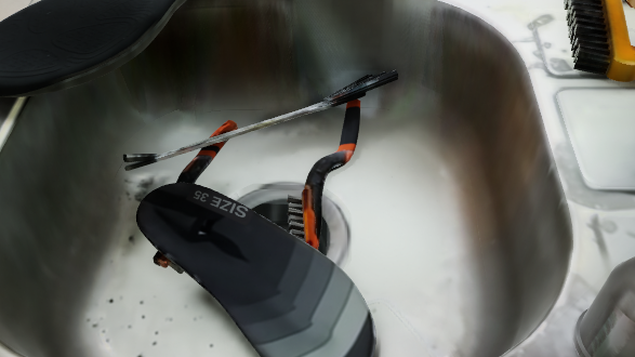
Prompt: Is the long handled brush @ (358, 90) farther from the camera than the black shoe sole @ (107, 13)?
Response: Yes.

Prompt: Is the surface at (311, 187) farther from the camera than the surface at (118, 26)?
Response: Yes.

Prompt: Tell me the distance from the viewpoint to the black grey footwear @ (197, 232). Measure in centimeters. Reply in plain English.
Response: 43.6 cm from the camera.

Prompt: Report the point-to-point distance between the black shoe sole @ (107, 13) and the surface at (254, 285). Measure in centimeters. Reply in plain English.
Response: Close to 22.2 cm.

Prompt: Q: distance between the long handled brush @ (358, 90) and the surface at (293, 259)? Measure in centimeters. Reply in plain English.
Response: Roughly 16.1 cm.

